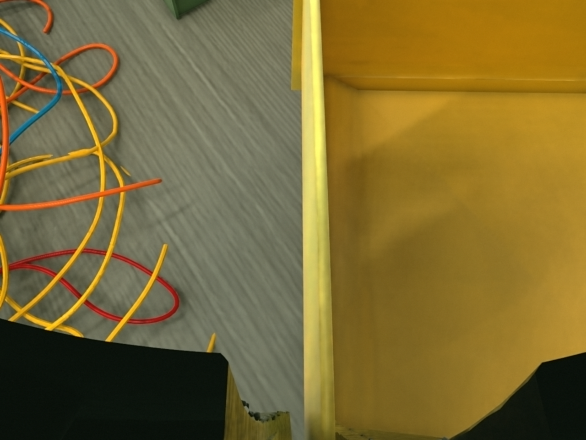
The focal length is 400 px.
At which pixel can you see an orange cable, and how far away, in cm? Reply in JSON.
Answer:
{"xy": [3, 105], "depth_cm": 13.4}

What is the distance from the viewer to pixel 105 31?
0.210 metres

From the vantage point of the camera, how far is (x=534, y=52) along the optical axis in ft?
0.398

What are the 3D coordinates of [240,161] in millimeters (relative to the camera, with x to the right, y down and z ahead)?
(-24, -27, 183)

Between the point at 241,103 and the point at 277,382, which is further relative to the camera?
the point at 241,103

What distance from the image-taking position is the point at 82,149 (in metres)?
0.182

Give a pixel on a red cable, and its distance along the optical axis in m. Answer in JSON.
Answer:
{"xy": [19, 265], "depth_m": 0.154}

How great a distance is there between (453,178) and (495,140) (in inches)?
0.81

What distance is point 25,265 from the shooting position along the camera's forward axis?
15.4cm

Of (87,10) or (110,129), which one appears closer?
(110,129)

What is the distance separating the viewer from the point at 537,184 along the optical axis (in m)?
0.126

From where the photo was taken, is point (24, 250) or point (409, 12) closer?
point (409, 12)

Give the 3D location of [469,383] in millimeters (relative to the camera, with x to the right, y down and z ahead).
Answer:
(46, 43, 106)

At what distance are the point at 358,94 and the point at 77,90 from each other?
0.448 feet

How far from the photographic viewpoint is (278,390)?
14.9cm

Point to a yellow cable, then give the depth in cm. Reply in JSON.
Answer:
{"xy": [9, 300], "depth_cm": 14.6}

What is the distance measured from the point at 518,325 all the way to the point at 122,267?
14.4 centimetres

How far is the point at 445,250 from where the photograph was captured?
11.8 centimetres

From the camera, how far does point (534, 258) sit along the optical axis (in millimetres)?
118

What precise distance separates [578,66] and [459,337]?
0.309 feet
